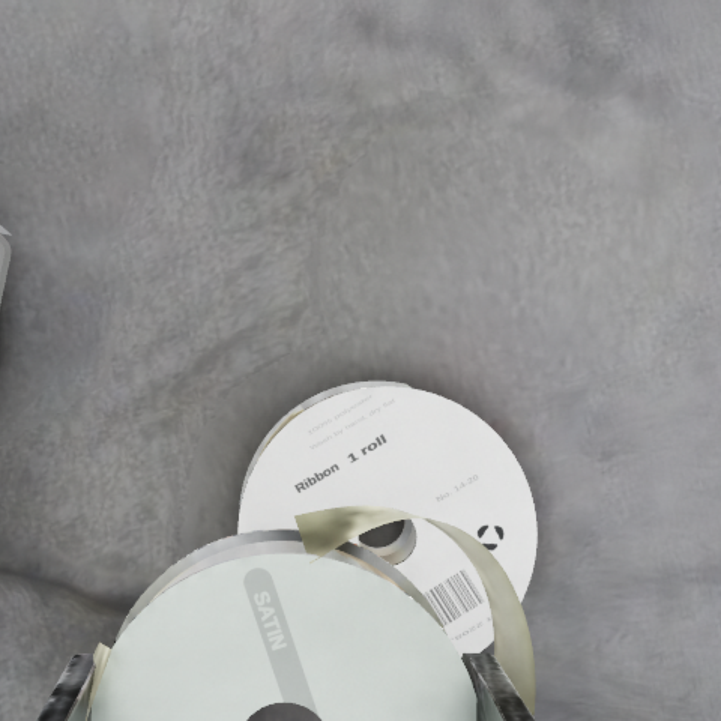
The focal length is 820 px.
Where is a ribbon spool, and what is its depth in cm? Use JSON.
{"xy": [272, 618], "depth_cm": 16.9}
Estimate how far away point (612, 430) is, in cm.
29.0
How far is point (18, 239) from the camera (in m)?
0.282
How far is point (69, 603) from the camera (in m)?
0.292
